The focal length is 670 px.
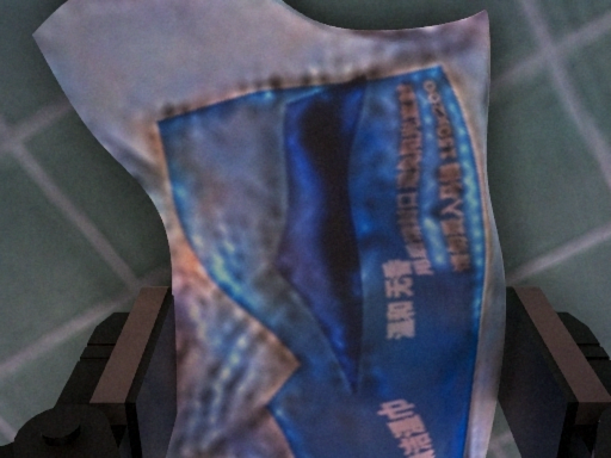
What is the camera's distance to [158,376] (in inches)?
4.32

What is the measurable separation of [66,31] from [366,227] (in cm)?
5.6

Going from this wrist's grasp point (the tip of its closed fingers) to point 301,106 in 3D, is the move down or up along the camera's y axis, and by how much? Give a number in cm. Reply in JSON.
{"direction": "up", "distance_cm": 3.9}

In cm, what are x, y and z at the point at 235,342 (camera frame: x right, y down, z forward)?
(-1.3, 2.0, 11.9)

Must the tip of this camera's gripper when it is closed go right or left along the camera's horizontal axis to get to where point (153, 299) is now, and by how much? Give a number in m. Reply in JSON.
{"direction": "left", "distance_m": 0.034}

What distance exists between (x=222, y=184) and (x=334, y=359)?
0.035m

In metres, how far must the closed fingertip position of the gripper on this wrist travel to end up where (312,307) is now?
0.021

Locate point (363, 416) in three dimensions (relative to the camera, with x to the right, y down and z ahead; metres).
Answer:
(0.010, 0.033, 0.116)

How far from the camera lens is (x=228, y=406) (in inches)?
4.80

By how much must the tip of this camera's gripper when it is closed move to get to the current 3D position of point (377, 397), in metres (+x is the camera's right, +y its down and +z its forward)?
(0.006, 0.009, -0.017)

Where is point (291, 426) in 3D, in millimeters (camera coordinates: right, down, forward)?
(-2, 35, 119)

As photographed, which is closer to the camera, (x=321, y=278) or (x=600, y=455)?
(x=600, y=455)

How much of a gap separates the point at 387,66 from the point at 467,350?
51 millimetres

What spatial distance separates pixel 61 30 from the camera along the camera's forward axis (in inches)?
3.99

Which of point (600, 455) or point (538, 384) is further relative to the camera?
point (538, 384)

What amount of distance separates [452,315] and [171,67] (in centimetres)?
6.1

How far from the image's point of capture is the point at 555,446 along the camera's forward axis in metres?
0.100

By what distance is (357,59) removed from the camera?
10.2 centimetres

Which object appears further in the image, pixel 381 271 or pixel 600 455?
pixel 381 271

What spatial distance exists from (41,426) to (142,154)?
0.153 ft

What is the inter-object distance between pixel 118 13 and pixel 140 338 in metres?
0.052

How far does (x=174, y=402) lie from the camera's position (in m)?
0.124

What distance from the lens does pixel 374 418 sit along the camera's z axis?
0.381 feet

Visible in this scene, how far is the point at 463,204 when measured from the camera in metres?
0.107

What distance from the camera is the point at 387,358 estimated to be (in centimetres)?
11.3
